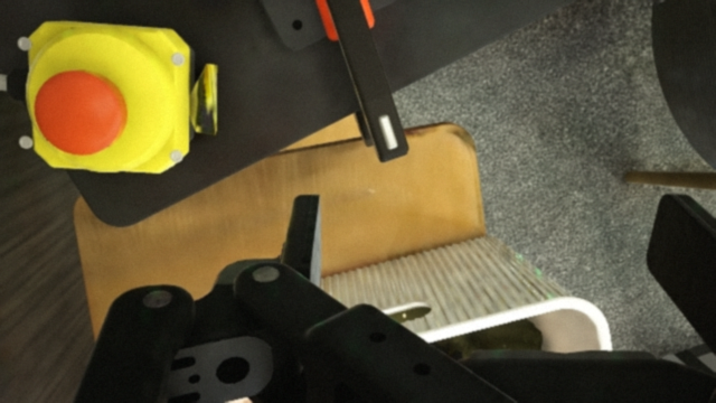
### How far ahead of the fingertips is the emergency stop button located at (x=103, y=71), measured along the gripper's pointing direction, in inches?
4.8

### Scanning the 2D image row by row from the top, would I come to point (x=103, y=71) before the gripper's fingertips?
Yes

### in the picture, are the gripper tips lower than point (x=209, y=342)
No

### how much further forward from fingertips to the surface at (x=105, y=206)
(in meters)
0.169

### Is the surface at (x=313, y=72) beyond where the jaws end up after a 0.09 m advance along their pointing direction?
Yes

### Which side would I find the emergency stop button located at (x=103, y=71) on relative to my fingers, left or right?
left

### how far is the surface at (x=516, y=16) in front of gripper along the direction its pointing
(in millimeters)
207

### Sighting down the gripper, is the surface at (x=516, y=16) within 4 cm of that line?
No

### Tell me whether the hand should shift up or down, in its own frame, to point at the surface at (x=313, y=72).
down

